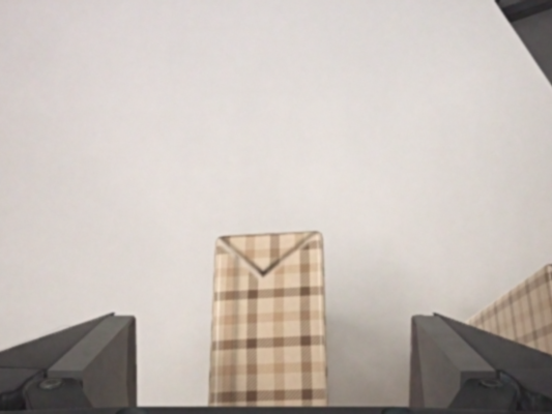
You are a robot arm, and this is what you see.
What depth would a depth sensor at the camera report for the spot at pixel 420,258? Spell it out.
Answer: twenty-eight centimetres
What depth would a depth sensor at the camera report for the beige plaid box at 259,371? Spell it out.
Answer: sixteen centimetres
What depth would a depth sensor at the camera report for the spot at pixel 304,196? Spell it out.
Answer: twenty-nine centimetres
What depth would a depth sensor at the camera report for the spot at pixel 454,331? Spell it out.
Answer: twelve centimetres
What depth would a depth sensor at the camera report for the spot at pixel 71,173? Spell it out.
Answer: twenty-nine centimetres
What depth would a depth sensor at the camera report for the spot at pixel 172,28? Spell it out.
Answer: thirty-three centimetres
Give me the range from the camera to the spot at pixel 296,179. Spell it out.
Answer: twenty-nine centimetres
What distance separates the spot at pixel 325,203 from the camera? Spell it out.
Answer: twenty-nine centimetres
